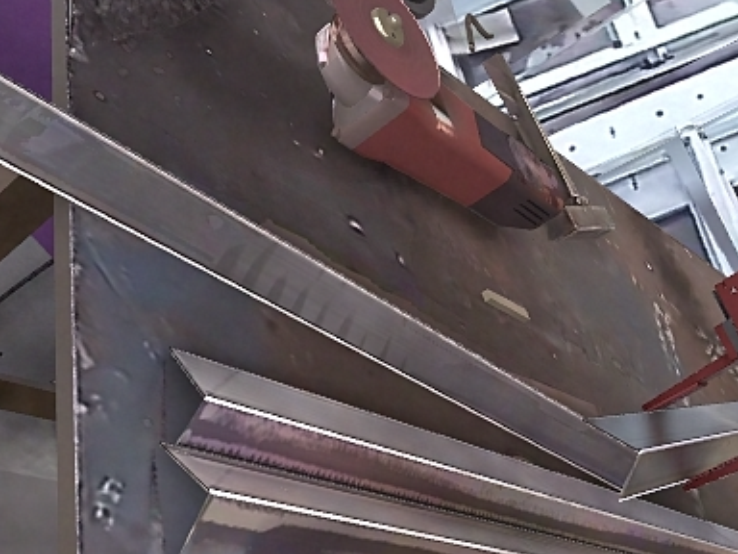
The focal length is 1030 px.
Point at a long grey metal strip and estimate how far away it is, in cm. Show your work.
Position in the image: (225, 241)
Opposite edges: (269, 305), (302, 250)
Span in the image = sqrt((302 - 269)^2 + (305 - 250)^2) = 64 px
Actual span: about 3.6 cm
Depth = focal length * actual span / span in the image = 1030 * 3.6 / 64 = 57.9 cm
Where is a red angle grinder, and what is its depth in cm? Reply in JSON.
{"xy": [358, 60], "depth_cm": 66.9}
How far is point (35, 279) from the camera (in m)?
1.140
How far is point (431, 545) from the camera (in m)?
0.541
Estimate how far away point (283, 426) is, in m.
0.503
